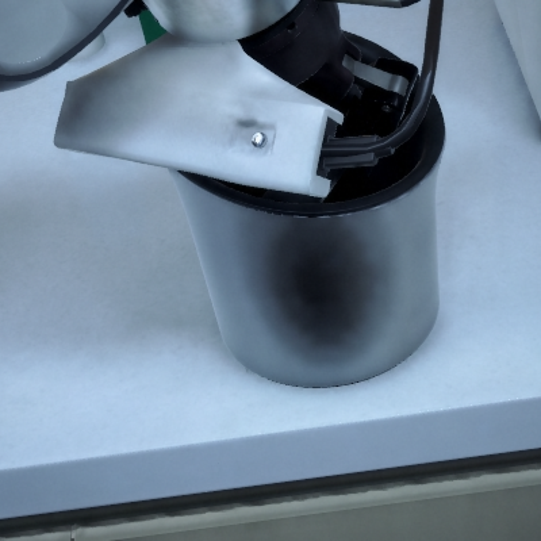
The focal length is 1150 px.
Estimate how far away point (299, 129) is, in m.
0.475
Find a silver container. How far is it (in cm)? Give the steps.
Position in the image: (341, 276)
Opposite edges: (206, 283), (438, 251)
Size in pixels = √((438 − 206)² + (283 − 251)²) = 234 px
True size ≈ 14.0 cm
Distance from the camera = focal length × true size ÷ size in pixels = 1150 × 14.0 ÷ 234 = 68.8 cm
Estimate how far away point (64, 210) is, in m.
0.896
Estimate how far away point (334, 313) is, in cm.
66.3
